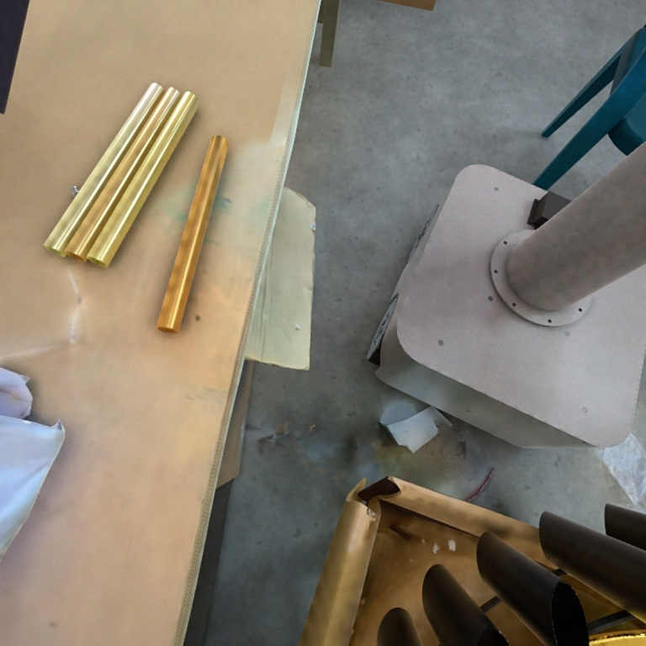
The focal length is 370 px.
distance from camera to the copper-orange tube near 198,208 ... 250 millimetres
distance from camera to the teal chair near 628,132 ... 876 millimetres
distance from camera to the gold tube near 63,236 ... 235 millimetres
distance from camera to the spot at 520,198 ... 952 millimetres
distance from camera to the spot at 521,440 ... 941 millimetres
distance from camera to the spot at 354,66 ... 1475 millimetres
